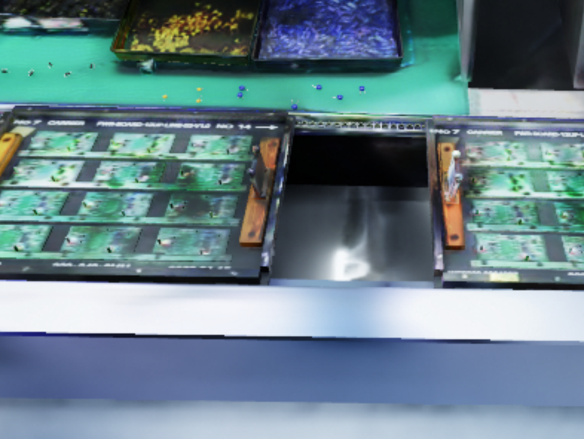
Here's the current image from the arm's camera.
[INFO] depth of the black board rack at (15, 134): 707 millimeters
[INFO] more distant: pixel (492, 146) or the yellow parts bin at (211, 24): the yellow parts bin at (211, 24)
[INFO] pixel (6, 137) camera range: 705 millimeters
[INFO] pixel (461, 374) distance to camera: 523 millimeters
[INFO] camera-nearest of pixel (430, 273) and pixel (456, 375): pixel (456, 375)
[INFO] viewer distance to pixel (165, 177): 651 millimeters
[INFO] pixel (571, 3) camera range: 671 millimeters
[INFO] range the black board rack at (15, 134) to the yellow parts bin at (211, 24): 260 millimeters
